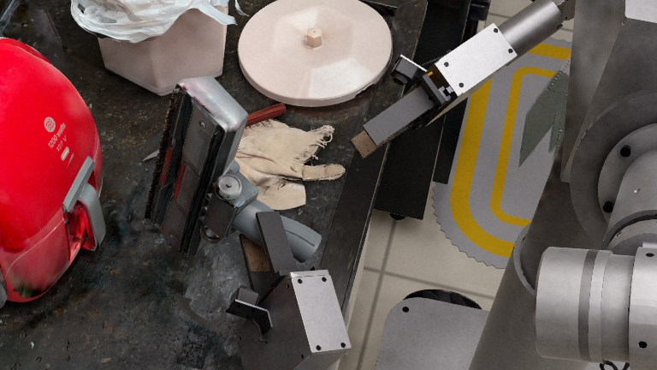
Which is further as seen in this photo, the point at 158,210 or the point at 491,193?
the point at 491,193

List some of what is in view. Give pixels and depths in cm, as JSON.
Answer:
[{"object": "knife", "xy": [257, 117], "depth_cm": 139.9}, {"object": "pink trash bin lid", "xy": [307, 47], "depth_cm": 146.4}]

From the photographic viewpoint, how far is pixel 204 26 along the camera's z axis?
1.36 metres

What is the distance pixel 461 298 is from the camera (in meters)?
2.06

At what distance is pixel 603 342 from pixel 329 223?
695 mm

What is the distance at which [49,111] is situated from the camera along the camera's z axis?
1080mm

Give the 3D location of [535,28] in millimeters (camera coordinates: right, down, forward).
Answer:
(234, -176, 1149)

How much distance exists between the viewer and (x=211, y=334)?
47.63 inches

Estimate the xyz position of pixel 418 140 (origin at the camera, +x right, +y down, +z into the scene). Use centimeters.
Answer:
(18.4, -9.1, 207.4)

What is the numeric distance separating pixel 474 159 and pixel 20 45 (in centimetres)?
154.4

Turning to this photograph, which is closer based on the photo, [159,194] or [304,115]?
[159,194]

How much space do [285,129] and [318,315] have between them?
0.47m

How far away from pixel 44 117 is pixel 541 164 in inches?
64.67

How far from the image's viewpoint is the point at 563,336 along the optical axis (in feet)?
2.13

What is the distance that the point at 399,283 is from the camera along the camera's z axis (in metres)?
2.27

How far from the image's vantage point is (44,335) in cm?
119.7

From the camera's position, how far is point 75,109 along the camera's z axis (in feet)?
3.70

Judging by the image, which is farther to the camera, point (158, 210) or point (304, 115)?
point (304, 115)
